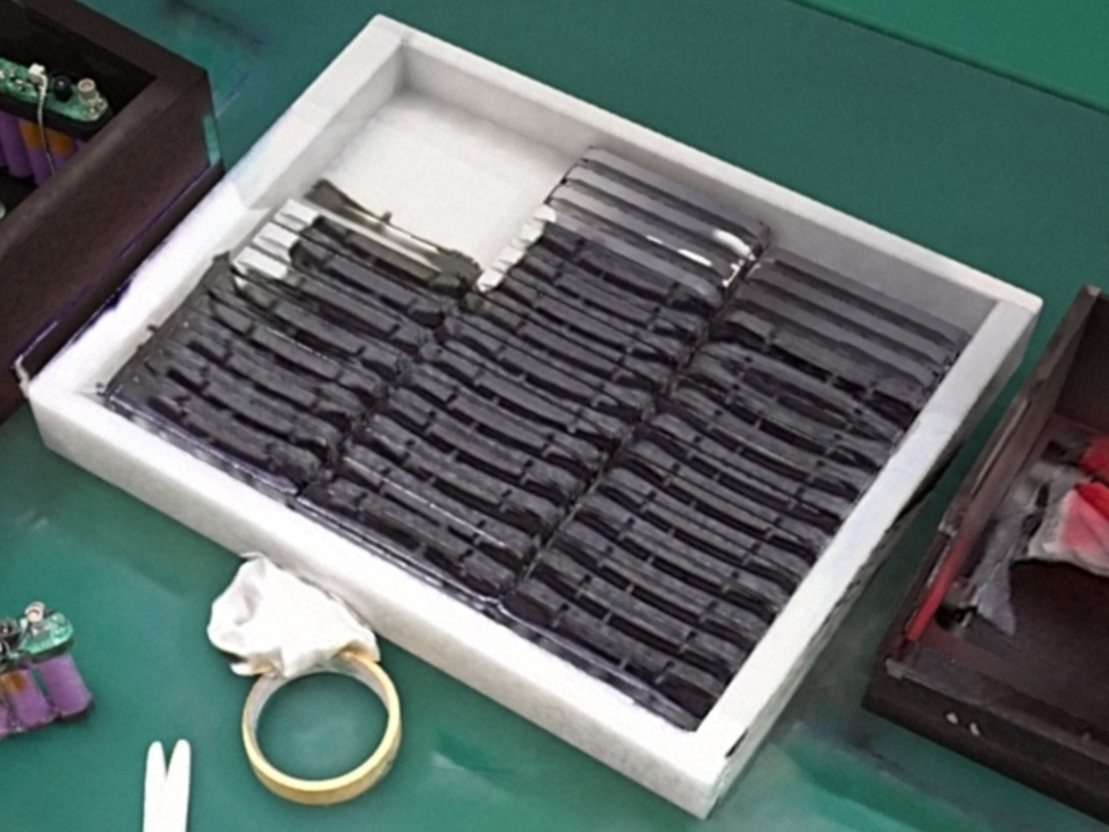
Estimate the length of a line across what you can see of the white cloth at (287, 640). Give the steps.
Real span ≈ 5.7 cm
Opposite edges: (262, 671), (326, 594)
Span in the image = √((326 - 262)² + (671 - 594)²) = 100 px
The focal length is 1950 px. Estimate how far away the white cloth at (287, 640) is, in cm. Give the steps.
Distance from the camera = focal length × real span / span in the image = 1950 × 5.7 / 100 = 111.2 cm
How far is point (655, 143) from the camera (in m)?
1.180
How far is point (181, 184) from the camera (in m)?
1.208
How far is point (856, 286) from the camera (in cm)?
112.5
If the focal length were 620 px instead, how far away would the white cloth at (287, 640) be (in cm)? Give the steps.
Distance from the camera = focal length × real span / span in the image = 620 × 5.7 / 100 = 35.3 cm
